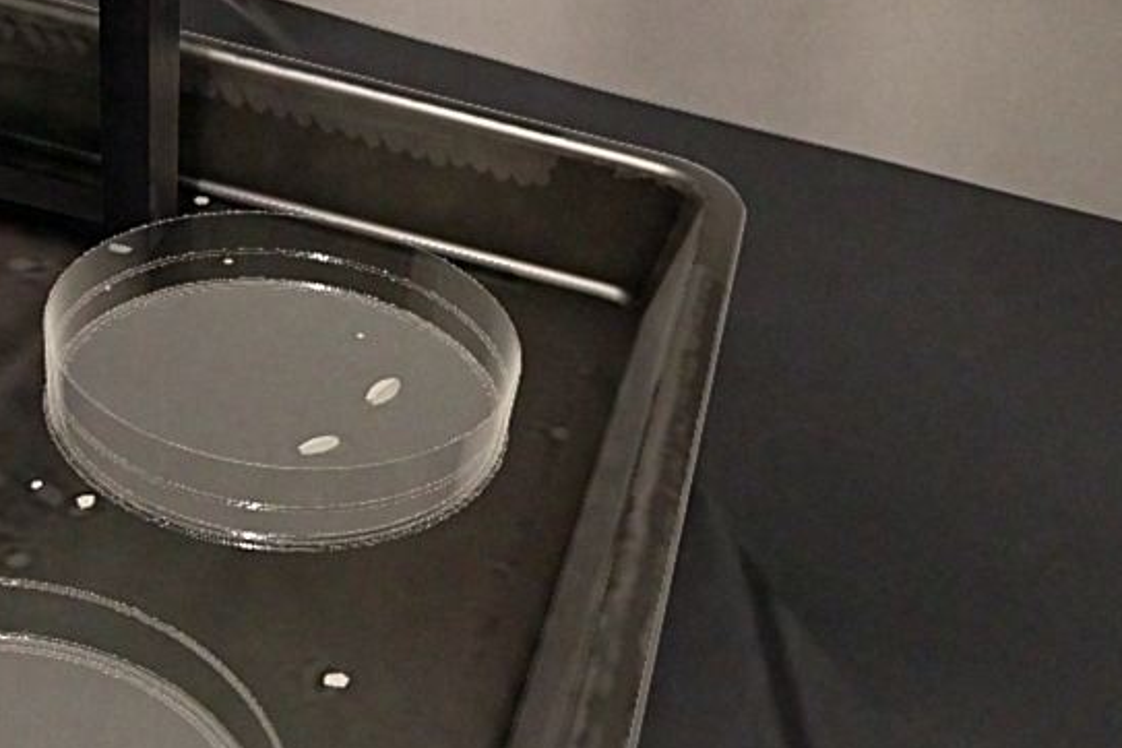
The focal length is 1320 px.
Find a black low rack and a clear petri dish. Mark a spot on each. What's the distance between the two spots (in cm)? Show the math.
Black low rack: at (141, 58), depth ≈ 27.8 cm
Clear petri dish: at (240, 403), depth ≈ 26.1 cm
Gap across the image ≈ 7.7 cm
Depth gap = 27.8 - 26.1 = 1.7 cm
Distance = sqrt(gap across the image^2 + depth gap^2) = sqrt(7.7^2 + 1.7^2) = 7.9 cm
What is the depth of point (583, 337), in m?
0.309
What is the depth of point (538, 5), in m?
0.444
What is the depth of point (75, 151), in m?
0.332
